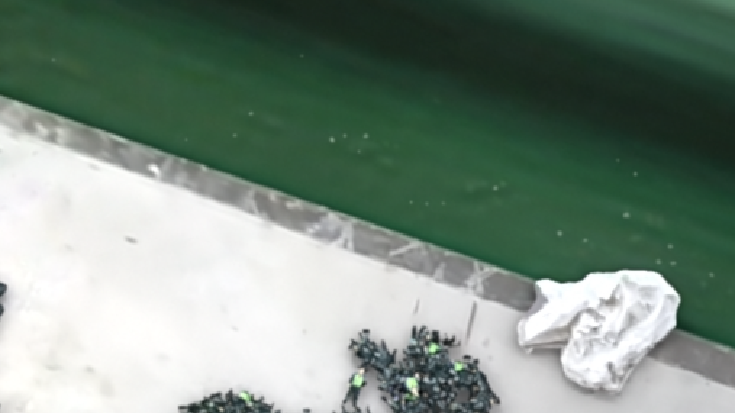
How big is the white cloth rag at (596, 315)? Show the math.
Physical span ≈ 10.0 cm
Opposite edges: (540, 281), (650, 349)
Span in pixels = sqrt((650 - 540)^2 + (349 - 281)^2) = 129 px
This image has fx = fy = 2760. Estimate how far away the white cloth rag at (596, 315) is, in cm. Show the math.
Distance = focal length * physical span / span in pixels = 2760 * 10.0 / 129 = 214.0 cm
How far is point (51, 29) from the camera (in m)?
2.278
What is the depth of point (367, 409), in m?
2.086
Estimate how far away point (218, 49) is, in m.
2.265
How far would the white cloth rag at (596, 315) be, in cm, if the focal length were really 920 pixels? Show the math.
Distance = focal length * physical span / span in pixels = 920 * 10.0 / 129 = 71.3 cm
